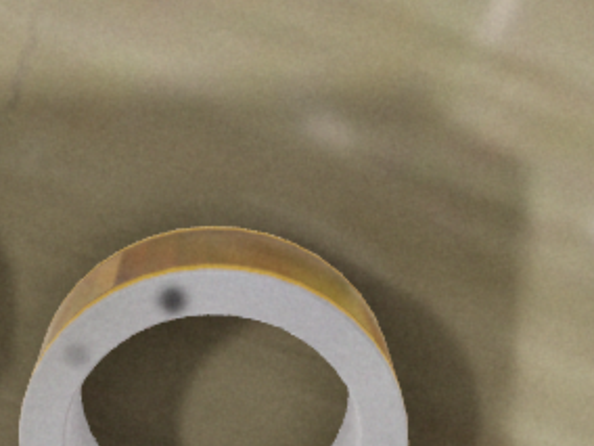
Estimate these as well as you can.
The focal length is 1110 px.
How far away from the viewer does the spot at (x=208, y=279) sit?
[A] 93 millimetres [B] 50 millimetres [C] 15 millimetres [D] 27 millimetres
A
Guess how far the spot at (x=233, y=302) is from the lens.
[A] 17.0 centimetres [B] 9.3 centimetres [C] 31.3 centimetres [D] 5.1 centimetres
B
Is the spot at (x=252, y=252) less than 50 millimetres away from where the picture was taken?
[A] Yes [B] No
B
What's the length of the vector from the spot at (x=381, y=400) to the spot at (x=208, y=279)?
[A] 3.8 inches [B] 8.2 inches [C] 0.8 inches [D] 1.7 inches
C
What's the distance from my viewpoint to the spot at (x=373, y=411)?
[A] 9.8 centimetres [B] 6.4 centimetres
A
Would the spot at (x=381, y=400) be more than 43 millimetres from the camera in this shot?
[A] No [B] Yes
B
